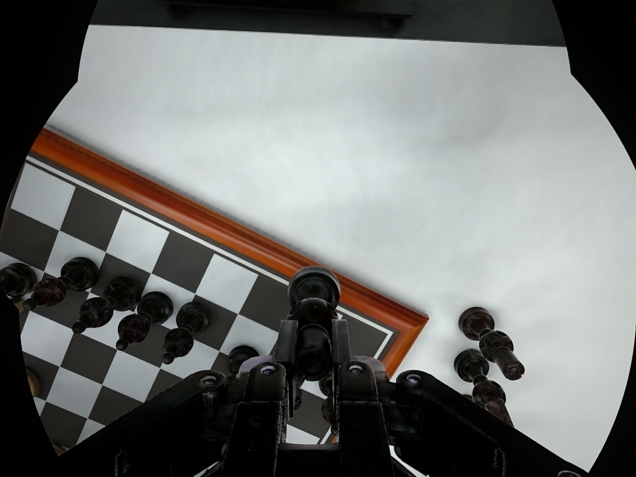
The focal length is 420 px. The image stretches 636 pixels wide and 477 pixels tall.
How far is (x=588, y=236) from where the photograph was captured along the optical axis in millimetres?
348

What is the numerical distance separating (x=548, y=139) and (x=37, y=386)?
0.47 m

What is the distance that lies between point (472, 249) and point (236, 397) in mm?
273

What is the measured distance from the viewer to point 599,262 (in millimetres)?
354

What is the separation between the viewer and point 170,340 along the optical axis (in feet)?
0.98

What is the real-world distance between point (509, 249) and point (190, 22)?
0.93 meters

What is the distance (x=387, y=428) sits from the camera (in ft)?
0.43

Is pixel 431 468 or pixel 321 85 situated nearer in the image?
pixel 431 468

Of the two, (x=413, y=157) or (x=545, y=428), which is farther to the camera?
(x=545, y=428)

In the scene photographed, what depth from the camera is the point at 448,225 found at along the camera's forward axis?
347mm

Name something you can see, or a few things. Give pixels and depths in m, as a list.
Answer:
- black rook (313, 285): 0.229 m
- black pawn (97, 314): 0.295 m

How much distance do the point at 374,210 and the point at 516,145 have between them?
0.12 m

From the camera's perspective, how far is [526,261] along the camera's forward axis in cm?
35.4

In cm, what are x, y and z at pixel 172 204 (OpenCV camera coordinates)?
(-11.3, -2.7, 32.5)

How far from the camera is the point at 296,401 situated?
31.2 centimetres

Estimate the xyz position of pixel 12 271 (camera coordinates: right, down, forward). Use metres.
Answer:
(-0.242, 0.026, 0.329)

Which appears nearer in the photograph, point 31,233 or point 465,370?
point 31,233

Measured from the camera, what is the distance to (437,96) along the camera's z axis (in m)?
0.32
